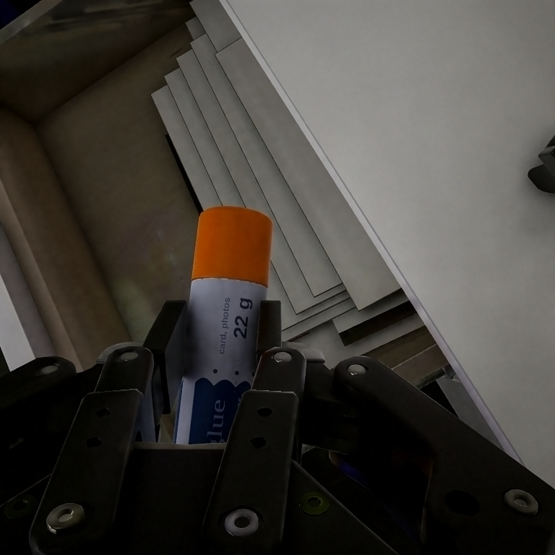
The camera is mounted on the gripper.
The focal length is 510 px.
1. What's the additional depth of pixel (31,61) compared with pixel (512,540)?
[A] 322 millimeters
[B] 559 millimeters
[A] 322 millimeters
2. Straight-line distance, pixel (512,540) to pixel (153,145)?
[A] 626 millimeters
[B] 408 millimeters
[B] 408 millimeters
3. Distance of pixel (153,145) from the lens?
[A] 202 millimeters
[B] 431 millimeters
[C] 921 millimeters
[B] 431 millimeters
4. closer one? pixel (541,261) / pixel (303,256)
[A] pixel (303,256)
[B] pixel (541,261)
[B] pixel (541,261)
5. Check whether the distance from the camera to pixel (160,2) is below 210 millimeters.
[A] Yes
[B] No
[B] No
